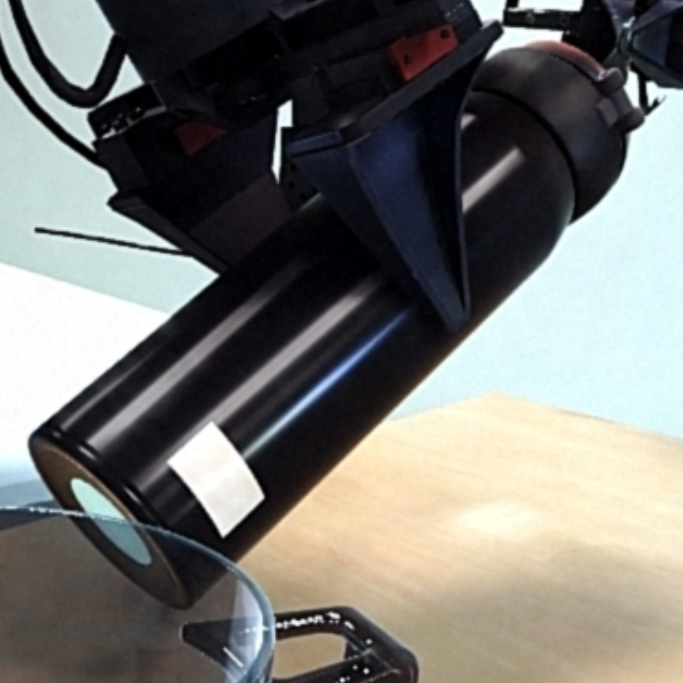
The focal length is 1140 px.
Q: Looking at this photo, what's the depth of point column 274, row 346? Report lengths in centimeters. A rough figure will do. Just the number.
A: 31
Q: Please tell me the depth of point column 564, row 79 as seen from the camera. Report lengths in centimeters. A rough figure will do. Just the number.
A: 37
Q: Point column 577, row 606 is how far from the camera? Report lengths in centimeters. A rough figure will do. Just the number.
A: 41
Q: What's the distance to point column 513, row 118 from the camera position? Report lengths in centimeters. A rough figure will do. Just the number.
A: 36
